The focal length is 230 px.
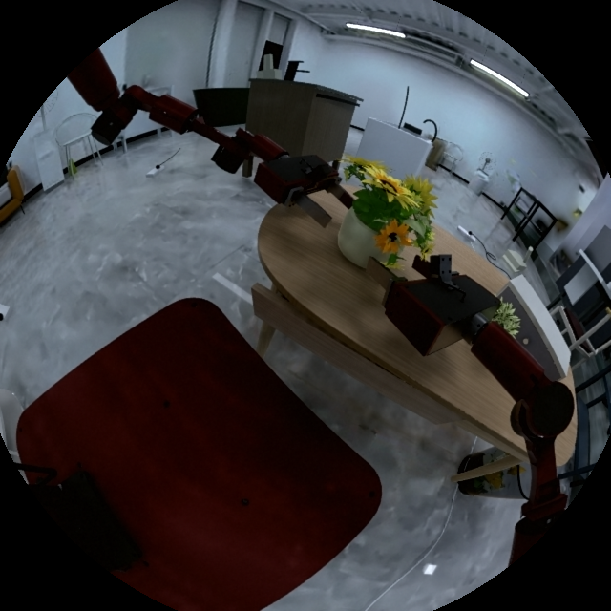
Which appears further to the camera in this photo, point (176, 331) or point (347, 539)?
point (176, 331)

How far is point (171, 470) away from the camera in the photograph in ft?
0.774

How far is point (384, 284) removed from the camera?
0.285 meters

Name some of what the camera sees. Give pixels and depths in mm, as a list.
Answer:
- potted sunflower plant (385,231): 224 mm

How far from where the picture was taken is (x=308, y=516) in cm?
23.7

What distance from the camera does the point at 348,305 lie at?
0.313 m

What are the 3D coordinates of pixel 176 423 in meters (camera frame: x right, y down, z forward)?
(-0.201, 0.183, 0.282)

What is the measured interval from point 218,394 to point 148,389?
12.5 cm

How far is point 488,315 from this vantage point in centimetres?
23.1

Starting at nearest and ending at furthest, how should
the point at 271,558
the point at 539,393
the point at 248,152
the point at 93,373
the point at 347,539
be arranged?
the point at 539,393
the point at 271,558
the point at 347,539
the point at 93,373
the point at 248,152

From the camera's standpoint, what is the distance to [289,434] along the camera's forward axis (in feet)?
1.028

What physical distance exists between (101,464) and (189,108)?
691 mm

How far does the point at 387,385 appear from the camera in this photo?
12.70 inches

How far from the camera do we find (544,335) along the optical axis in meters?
0.270

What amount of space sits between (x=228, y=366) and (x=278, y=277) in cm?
17.4

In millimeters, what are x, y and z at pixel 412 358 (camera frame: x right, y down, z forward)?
(145, 72, 280)

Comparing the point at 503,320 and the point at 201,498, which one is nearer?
the point at 201,498

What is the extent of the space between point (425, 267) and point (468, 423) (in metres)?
0.305
